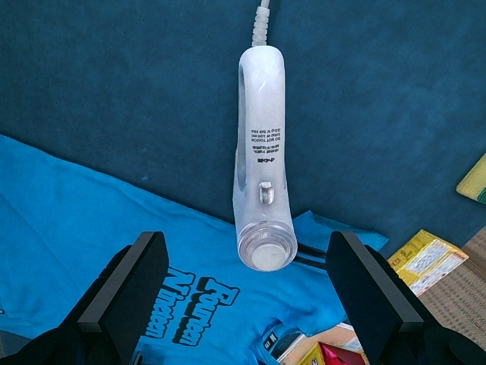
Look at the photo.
(1) Compute the x-y correction (tool frame, no approach) needed to point the gripper at the white steamer @ <264, 112>. Measure in centimetres. Leave out the unit. Positive means right and up.
Solution: 1.3, 4.8
(2) How far are the fingers' ends from the steamer cord @ <261, 23> (centimetres)? Leave out the unit.
Solution: 16.7
(3) If I'm looking through this camera, how far away is the white steamer @ <264, 112> (centimetres)? Leave out the unit.
Solution: 14.0
(4) Move the end effector until it points at point <115, 6> — how far in each direction, sideways and vertical (centimetres)? Leave out the unit. Count right and up as positive.
Solution: -12.1, 13.3
(5) Tell me the sideways distance I'd have to cover to line up with point <108, 239>. Measure in centimetres. Leave out the unit. Positive means right.
Solution: -20.3
(6) Sideways, where's point <215, 223> compared to the fingertips (centimetres)? Leave out the unit. Use signs: + is right.
Solution: -4.1
(7) Along the tool's pointing axis, how far past the tip is point <215, 223> (centimetres)? Leave out the unit.
Solution: 16.8
(8) Would the gripper still be short of point <115, 6> after advancing 40 centimeters in the direction it points?
Solution: No
